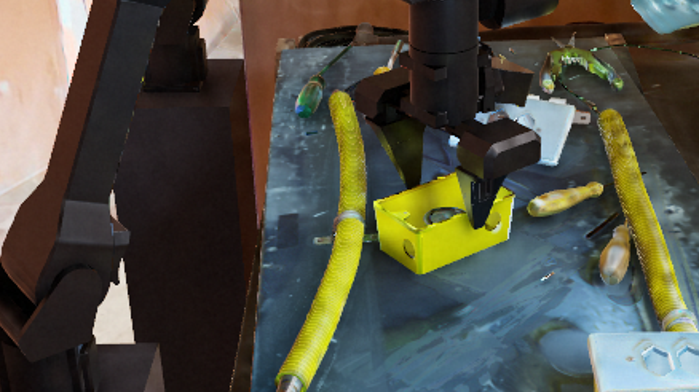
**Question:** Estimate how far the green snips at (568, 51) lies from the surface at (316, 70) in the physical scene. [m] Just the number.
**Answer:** 0.29

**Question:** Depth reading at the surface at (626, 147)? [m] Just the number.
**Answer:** 1.30

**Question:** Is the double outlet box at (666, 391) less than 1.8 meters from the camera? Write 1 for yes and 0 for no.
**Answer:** 1

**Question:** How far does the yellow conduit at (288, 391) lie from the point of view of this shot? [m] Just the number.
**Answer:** 0.99

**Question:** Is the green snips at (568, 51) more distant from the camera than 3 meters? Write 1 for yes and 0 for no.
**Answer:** 0

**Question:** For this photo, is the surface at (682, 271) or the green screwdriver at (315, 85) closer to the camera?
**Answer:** surface at (682, 271)

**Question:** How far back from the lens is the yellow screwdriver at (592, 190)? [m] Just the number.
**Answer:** 1.26

